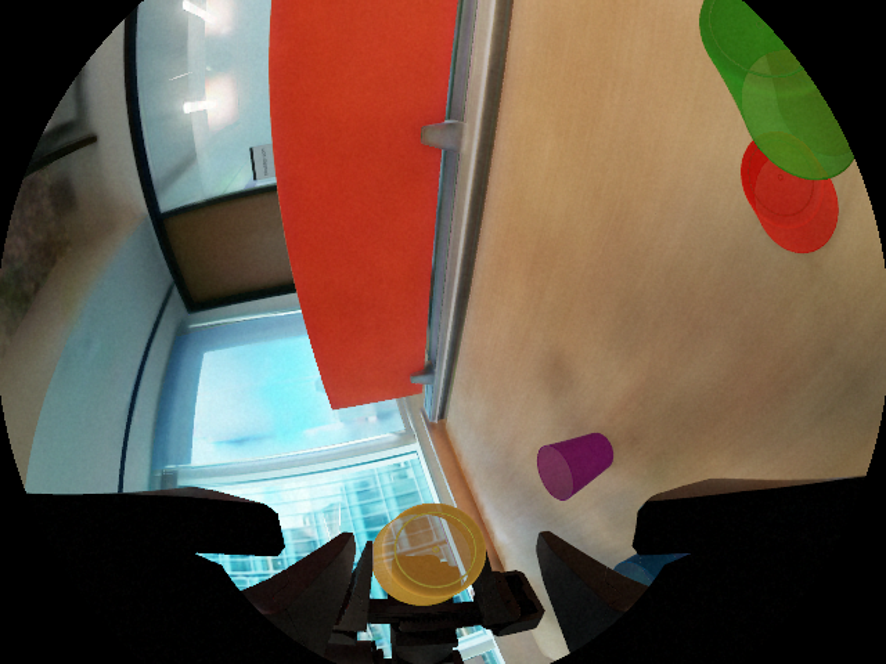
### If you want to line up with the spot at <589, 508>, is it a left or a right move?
right

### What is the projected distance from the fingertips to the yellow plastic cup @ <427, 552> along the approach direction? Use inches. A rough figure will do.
1 in

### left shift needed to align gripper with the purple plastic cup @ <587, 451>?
nope

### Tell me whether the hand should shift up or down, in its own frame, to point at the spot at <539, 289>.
up

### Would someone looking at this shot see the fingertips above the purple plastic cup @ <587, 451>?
nope

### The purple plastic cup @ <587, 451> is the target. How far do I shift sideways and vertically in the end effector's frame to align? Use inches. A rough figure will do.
7 in to the right, 3 in down

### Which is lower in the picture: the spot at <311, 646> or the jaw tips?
the spot at <311, 646>

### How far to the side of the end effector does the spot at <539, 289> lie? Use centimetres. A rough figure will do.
14 cm to the right

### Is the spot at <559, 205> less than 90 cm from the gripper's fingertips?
yep

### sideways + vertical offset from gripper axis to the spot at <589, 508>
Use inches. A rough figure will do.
9 in to the right, 8 in down

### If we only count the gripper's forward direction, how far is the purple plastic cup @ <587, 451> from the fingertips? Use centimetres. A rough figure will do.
22 cm

